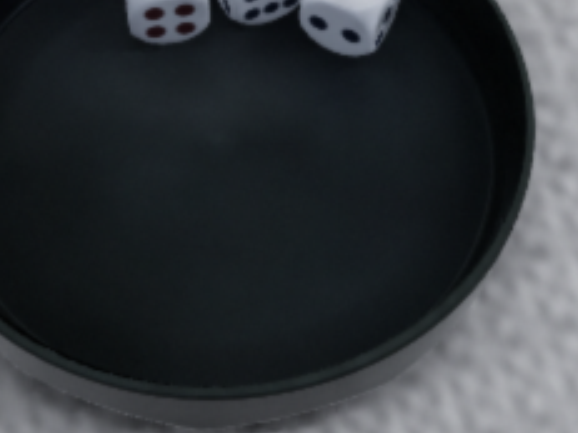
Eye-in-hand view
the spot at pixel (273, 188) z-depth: 217 millimeters
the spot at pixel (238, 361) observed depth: 206 millimeters
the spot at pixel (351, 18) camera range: 219 millimeters
